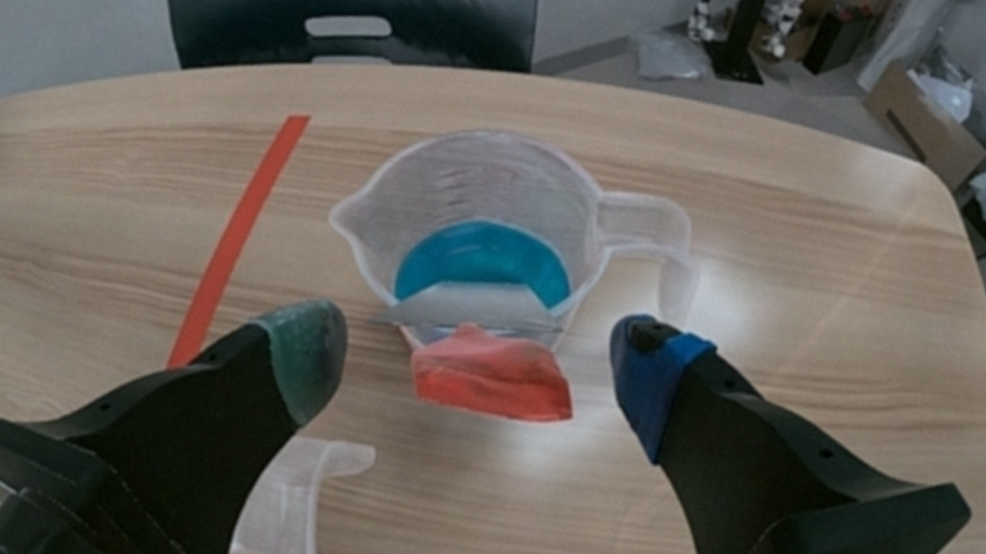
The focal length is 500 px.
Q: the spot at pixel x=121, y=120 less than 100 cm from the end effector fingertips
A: Yes.
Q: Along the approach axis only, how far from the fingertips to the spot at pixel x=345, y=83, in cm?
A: 26.5 cm ahead.
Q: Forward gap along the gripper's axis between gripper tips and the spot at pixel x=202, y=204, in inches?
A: About 6.4 in, forward only.
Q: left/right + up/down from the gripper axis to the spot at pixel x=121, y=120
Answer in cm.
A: Move 35.8 cm left and 2.7 cm up.
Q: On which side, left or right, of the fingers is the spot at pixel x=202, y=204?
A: My answer: left.
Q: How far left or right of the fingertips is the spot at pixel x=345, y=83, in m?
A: I'd say 0.130 m left.
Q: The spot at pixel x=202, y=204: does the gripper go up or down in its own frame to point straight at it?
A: It's down.
